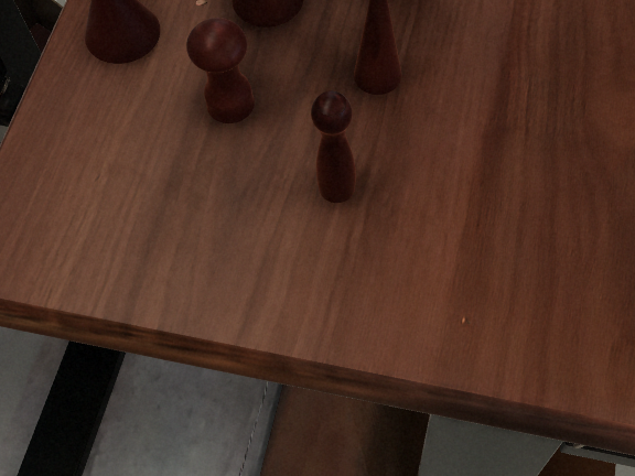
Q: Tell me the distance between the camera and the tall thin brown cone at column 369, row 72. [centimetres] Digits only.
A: 45.5
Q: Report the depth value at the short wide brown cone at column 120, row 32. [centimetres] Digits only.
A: 47.2
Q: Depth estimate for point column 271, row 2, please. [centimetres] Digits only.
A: 47.9
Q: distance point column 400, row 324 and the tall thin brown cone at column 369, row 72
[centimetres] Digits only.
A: 13.0
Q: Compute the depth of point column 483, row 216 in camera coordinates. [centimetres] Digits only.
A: 43.3
